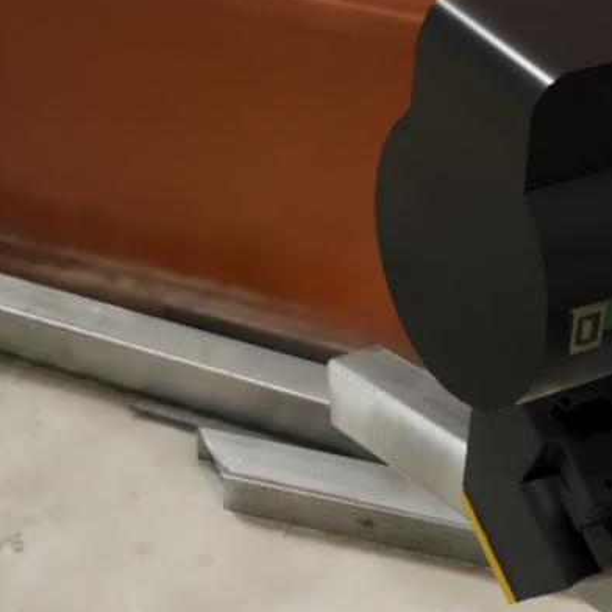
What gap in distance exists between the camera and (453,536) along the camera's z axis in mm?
696

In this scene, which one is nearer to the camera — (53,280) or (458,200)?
(458,200)

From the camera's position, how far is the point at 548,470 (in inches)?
15.82

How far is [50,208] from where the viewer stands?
32.61 inches

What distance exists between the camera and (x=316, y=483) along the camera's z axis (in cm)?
71.9

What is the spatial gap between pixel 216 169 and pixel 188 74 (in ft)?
0.144

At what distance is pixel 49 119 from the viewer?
81.6cm

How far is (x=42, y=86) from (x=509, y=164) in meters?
0.559

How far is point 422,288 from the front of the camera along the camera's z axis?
320 millimetres

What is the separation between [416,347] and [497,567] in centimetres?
13.6

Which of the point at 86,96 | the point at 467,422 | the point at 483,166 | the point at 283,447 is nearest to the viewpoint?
the point at 483,166

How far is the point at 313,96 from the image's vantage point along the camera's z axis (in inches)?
29.22

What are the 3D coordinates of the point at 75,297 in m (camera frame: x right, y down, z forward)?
(-0.110, -0.004, 0.823)

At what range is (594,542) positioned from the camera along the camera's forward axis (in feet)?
1.304

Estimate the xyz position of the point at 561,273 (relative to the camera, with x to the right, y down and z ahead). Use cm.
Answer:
(4.2, -0.5, 28.3)
